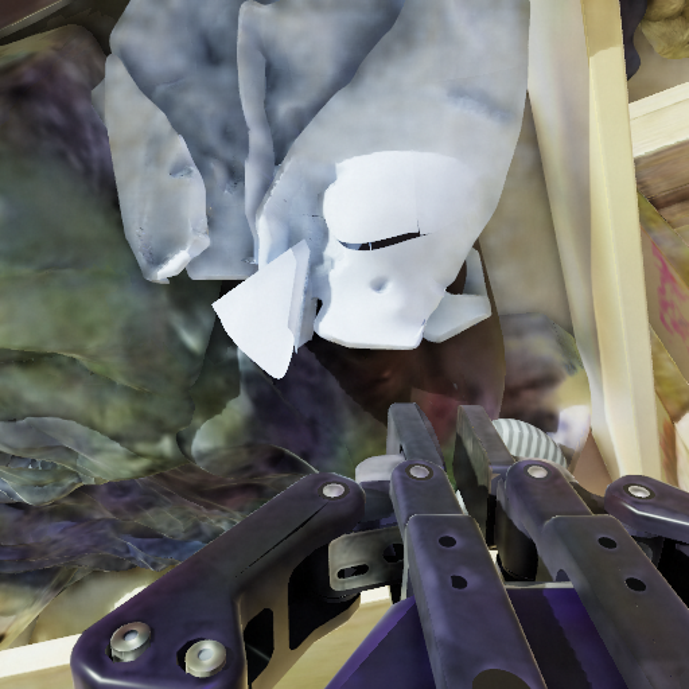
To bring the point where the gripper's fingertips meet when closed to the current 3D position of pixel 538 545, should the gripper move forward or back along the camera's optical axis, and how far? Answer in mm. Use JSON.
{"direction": "back", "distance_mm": 63}

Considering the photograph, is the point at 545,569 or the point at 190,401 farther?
the point at 190,401

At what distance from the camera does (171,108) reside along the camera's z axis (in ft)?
0.913

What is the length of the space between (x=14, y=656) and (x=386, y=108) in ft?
1.376

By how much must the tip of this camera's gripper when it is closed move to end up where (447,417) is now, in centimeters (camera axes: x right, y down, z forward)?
(3.4, 1.7, 17.8)

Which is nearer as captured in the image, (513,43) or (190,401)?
(513,43)

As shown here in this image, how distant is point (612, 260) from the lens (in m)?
0.281

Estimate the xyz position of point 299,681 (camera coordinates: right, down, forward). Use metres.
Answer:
(-0.030, 0.226, 0.413)

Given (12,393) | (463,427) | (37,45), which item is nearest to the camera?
(463,427)

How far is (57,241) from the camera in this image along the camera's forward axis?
272mm

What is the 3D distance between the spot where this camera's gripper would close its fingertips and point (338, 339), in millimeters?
125

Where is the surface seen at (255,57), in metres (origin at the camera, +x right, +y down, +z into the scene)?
(-0.038, -0.122, 0.262)

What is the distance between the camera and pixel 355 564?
0.118 metres

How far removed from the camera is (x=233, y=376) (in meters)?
0.341

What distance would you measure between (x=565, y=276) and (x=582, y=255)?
0.284 feet

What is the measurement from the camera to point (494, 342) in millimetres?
396

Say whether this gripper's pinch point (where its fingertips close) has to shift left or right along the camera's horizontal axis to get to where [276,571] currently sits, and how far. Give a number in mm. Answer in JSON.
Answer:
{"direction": "left", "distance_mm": 35}

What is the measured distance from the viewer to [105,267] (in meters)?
0.297

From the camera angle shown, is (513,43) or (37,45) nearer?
(513,43)

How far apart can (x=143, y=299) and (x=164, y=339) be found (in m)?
0.023

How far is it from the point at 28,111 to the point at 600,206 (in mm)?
255

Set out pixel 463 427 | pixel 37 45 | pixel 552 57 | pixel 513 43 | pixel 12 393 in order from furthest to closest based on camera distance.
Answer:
pixel 12 393 → pixel 37 45 → pixel 552 57 → pixel 513 43 → pixel 463 427

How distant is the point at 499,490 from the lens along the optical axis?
0.130 meters

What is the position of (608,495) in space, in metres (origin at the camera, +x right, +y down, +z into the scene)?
(0.051, 0.029, 0.120)

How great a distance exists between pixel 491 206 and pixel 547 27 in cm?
8.0

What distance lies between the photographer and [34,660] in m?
0.403

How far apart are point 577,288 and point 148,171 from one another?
0.273m
